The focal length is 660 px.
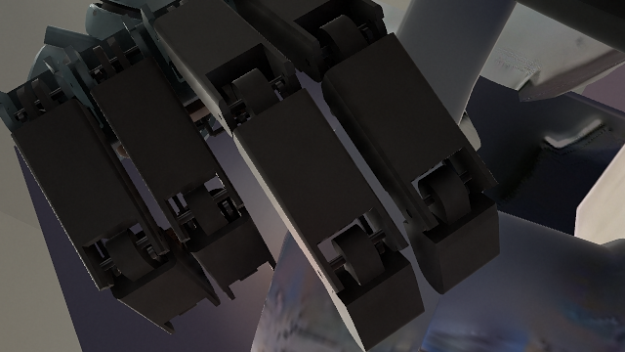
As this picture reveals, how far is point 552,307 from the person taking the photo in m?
0.183

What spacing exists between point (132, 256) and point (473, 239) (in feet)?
0.307

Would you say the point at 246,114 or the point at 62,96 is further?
the point at 62,96

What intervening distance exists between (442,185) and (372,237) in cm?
2.1

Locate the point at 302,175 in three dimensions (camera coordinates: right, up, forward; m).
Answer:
(-0.002, 0.000, 0.156)

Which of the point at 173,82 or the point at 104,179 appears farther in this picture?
the point at 173,82

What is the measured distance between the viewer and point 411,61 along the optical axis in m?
0.164

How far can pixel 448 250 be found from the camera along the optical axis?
166mm

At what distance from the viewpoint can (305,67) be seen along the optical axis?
0.571 feet

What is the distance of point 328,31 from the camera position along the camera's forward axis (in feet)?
0.544

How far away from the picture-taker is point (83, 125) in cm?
18.7

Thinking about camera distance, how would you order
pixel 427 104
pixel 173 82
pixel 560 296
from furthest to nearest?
pixel 173 82 > pixel 560 296 > pixel 427 104

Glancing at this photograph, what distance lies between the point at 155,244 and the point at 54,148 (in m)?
0.040

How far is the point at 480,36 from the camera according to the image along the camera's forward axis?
198mm

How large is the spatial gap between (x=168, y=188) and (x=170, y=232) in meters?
0.059

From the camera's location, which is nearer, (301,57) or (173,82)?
(301,57)

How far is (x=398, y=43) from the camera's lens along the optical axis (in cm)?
16.4

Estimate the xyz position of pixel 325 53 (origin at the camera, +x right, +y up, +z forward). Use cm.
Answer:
(0.3, 3.1, 16.9)

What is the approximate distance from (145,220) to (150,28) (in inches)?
2.39

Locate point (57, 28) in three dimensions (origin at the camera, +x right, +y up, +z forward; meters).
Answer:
(-0.169, 0.097, 0.436)

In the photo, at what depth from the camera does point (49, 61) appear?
7.49 inches

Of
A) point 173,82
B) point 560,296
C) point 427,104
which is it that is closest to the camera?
point 427,104
